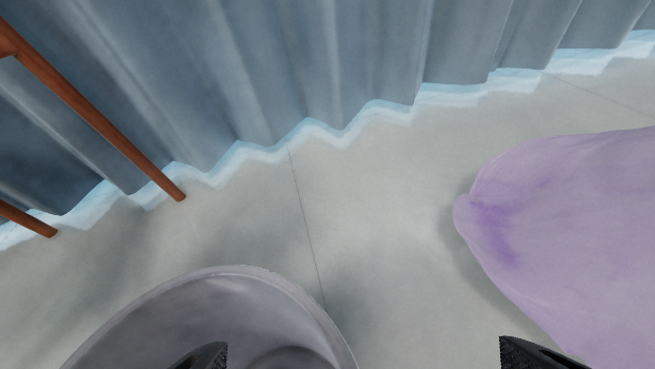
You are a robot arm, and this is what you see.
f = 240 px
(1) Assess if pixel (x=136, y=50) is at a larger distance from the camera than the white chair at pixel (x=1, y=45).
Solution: Yes
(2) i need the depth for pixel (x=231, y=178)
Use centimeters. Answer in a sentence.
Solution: Along the camera's viewing axis, pixel (x=231, y=178) is 62.6cm out.
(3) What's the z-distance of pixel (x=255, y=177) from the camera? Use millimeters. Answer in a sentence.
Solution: From where the picture was taken, pixel (x=255, y=177) is about 615mm away.
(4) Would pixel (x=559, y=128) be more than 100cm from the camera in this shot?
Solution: No
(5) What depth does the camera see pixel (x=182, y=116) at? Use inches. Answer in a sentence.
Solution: In camera coordinates, pixel (x=182, y=116) has a depth of 20.2in.
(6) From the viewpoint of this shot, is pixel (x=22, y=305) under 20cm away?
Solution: No
